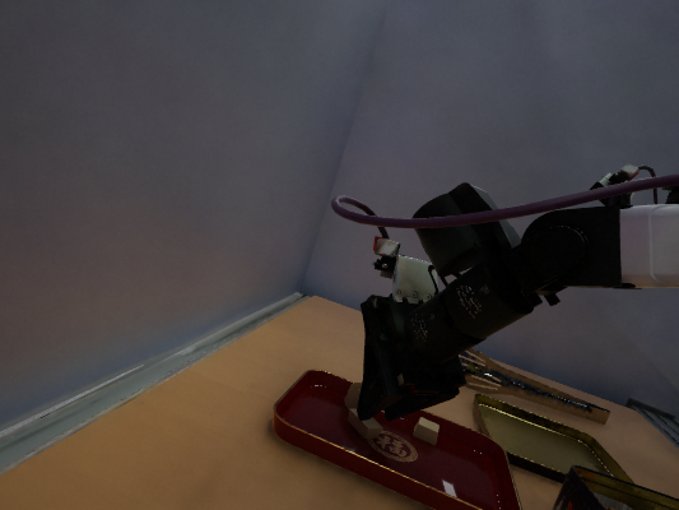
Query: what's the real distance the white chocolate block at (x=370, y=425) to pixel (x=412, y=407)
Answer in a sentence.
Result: A straight line from the white chocolate block at (x=370, y=425) to pixel (x=412, y=407) would be 1.9 inches long.
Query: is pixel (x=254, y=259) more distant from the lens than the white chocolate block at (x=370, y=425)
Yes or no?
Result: yes
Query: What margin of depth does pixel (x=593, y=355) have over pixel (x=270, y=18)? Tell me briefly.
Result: The extra depth of pixel (x=593, y=355) over pixel (x=270, y=18) is 19.4 inches.
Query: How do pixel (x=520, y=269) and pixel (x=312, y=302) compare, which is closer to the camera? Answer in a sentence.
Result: Of pixel (x=312, y=302) and pixel (x=520, y=269), the one nearer the lens is pixel (x=520, y=269).
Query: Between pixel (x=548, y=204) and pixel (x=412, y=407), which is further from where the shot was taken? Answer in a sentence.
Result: From the camera's viewpoint, the farther of pixel (x=412, y=407) and pixel (x=548, y=204) is pixel (x=412, y=407).
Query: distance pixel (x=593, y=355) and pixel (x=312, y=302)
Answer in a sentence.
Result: The segment joining pixel (x=593, y=355) and pixel (x=312, y=302) has a length of 23.9 inches.
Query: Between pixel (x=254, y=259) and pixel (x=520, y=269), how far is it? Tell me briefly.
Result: The distance from pixel (x=520, y=269) to pixel (x=254, y=259) is 19.1 inches.
